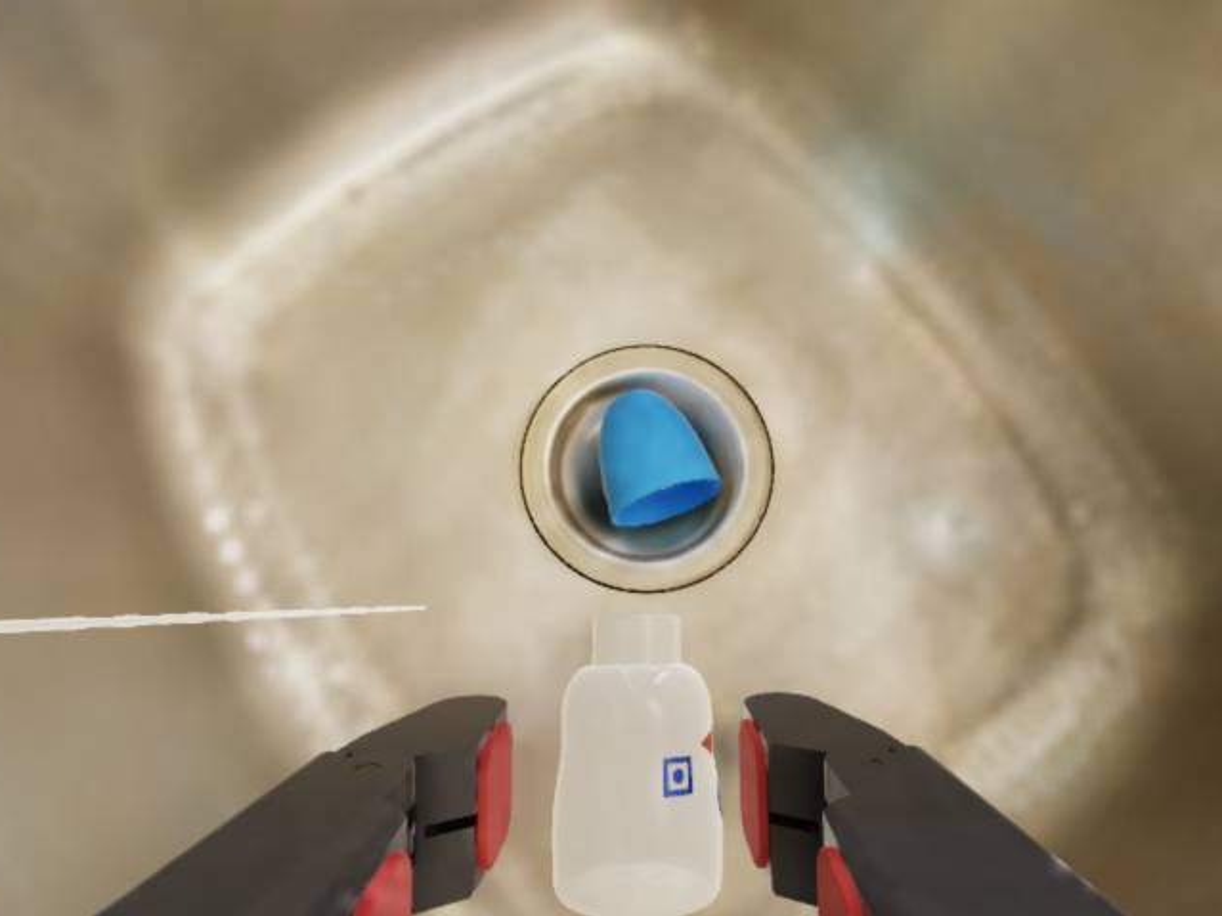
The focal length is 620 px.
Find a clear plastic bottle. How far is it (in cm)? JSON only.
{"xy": [612, 821], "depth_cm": 19.1}
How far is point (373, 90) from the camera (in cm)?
27.3
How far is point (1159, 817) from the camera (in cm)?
19.1
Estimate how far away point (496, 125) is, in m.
0.310
